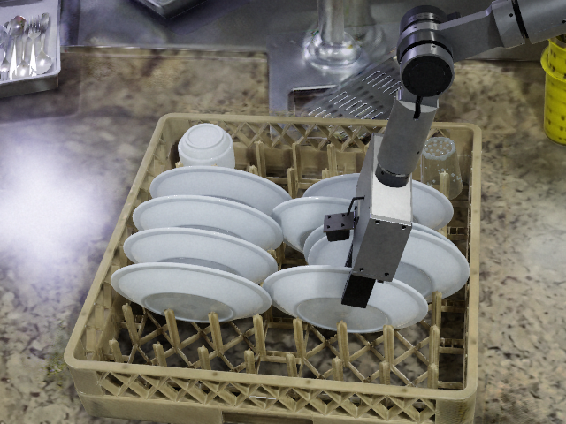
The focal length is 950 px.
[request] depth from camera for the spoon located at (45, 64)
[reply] 5.8 feet
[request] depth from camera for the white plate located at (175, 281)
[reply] 3.7 feet
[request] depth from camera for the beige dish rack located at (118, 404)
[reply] 3.9 feet
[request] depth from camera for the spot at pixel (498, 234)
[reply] 4.5 feet
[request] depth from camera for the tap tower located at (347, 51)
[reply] 5.4 feet
